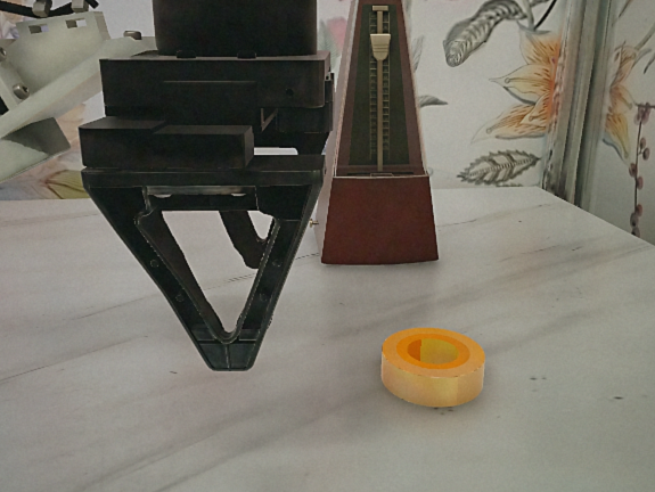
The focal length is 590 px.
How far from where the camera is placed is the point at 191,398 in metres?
0.291

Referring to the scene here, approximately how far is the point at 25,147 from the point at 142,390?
13.8 cm

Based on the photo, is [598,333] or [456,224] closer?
[598,333]

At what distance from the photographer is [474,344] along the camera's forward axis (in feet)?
1.008

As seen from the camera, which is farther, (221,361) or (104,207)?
(221,361)

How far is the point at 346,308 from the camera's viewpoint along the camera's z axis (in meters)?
0.388

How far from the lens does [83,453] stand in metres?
0.253

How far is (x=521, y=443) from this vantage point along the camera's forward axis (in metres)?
0.258

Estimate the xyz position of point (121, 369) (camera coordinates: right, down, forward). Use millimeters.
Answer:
(-108, 65, 316)

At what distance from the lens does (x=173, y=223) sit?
572 millimetres

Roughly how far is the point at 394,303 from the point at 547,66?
0.473 meters

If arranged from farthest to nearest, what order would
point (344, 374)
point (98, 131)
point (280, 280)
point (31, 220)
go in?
point (31, 220)
point (344, 374)
point (280, 280)
point (98, 131)

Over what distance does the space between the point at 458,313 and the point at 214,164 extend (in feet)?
0.844

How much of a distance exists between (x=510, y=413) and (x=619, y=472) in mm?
50

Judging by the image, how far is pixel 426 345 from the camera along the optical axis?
1.035 feet

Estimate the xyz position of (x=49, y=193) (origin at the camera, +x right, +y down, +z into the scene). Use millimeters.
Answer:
(-329, -63, 703)

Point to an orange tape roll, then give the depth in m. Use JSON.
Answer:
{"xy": [431, 378], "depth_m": 0.278}

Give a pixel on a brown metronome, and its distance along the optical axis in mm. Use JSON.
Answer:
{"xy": [394, 229], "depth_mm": 453}

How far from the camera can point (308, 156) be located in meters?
0.173
